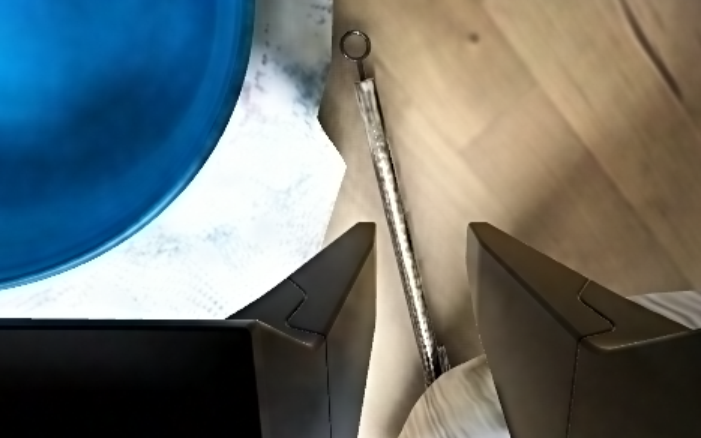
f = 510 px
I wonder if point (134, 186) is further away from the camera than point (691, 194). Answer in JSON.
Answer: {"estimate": false}
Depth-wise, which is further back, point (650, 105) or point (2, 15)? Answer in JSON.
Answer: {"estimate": "point (650, 105)"}
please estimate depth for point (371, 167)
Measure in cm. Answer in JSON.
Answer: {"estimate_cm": 15.0}
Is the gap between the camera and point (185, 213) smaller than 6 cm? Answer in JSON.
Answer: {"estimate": false}
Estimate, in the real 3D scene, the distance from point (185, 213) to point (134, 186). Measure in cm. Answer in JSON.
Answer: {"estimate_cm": 2.9}
